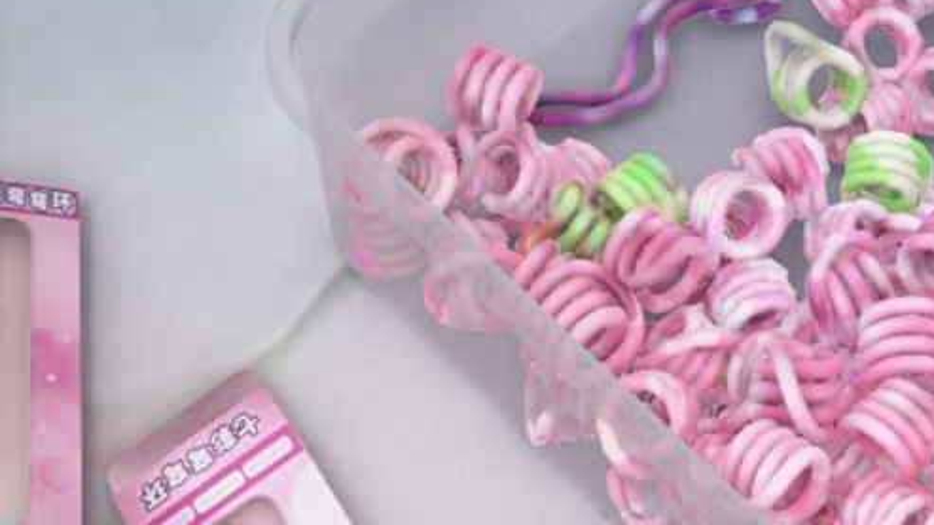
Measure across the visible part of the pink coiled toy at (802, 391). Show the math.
Real size ≈ 3.2 cm
Opposite edges: (752, 384), (839, 397)
Size in pixels = √((839 − 752)² + (397 − 384)²) = 88 px
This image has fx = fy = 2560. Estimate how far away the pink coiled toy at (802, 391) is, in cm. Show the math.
Distance from the camera = focal length × real size ÷ size in pixels = 2560 × 3.2 ÷ 88 = 93.1 cm
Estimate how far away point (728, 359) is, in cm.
103.9
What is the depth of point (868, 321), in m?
0.975
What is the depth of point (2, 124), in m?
1.121
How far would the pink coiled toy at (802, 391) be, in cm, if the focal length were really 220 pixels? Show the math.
Distance from the camera = focal length × real size ÷ size in pixels = 220 × 3.2 ÷ 88 = 8.0 cm
